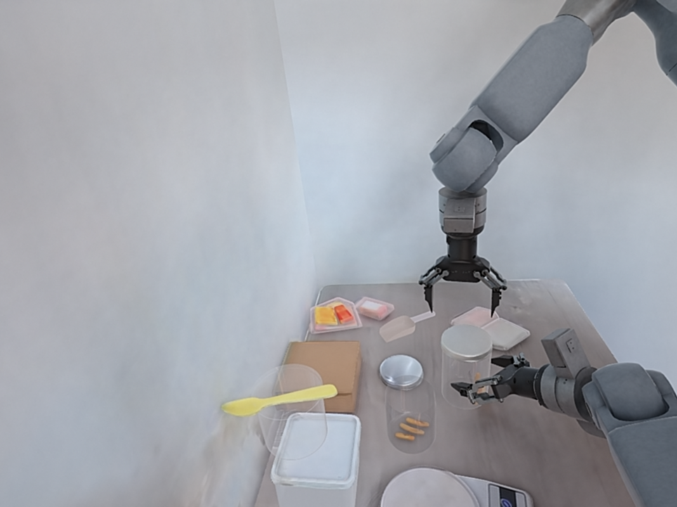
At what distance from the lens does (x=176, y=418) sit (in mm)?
494

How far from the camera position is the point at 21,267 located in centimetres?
30.4

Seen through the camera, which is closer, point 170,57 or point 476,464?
point 170,57

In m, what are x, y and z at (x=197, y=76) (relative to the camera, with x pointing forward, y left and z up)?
(0.574, 0.195, 0.245)

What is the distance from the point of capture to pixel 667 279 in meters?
1.130

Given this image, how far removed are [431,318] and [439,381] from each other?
0.221 meters

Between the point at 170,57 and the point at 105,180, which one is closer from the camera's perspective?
the point at 105,180

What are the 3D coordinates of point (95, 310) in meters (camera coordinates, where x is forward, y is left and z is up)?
(0.373, 0.218, -0.051)

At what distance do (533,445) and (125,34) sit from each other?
0.840 m

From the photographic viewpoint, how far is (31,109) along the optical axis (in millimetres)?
316

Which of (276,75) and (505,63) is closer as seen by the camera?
(505,63)

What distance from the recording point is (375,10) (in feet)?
3.037

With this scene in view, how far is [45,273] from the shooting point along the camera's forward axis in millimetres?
323

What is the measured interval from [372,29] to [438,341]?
29.20 inches

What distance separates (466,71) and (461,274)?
0.527 m

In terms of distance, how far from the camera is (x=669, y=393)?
1.619 feet

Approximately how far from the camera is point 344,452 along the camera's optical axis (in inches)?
25.20

